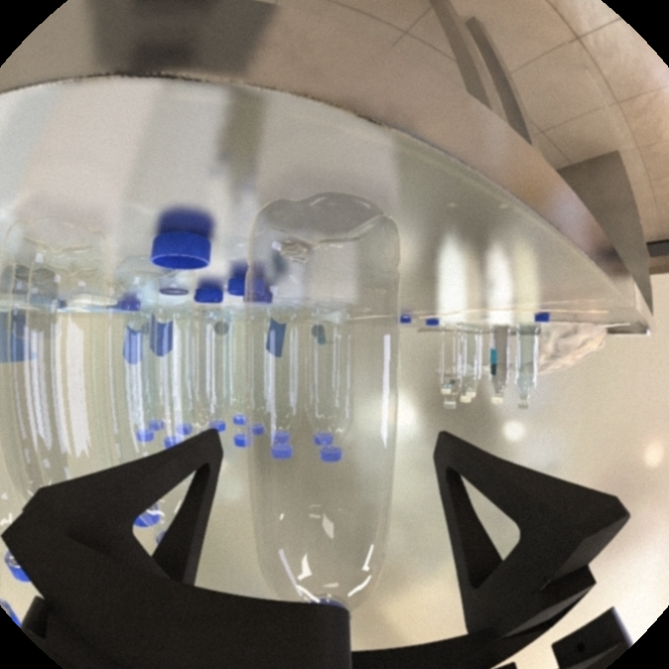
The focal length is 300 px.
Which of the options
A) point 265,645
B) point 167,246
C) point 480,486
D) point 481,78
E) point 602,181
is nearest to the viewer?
point 265,645

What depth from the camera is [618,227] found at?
0.851 metres

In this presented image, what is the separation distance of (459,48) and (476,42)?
0.237 meters

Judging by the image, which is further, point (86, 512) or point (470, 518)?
point (470, 518)

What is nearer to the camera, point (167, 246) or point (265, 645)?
point (265, 645)

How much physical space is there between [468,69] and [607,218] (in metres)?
1.162

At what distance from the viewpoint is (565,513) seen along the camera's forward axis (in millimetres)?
39

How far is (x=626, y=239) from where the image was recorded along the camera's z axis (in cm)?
82.2

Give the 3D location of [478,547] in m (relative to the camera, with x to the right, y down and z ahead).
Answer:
(0.049, 0.072, 0.074)

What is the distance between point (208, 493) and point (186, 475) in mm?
20

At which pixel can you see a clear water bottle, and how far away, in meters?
(316,379), 0.078 meters

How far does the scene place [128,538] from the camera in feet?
0.151

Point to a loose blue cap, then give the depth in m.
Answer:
(199,254), 0.117 m

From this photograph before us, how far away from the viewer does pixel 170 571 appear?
0.065m

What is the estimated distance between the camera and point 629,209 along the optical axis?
0.779m

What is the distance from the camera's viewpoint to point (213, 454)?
0.333 ft

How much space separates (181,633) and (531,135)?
73.5 cm

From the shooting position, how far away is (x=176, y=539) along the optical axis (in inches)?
2.91

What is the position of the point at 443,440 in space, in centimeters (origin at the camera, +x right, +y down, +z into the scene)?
(4.1, 4.0, 10.3)
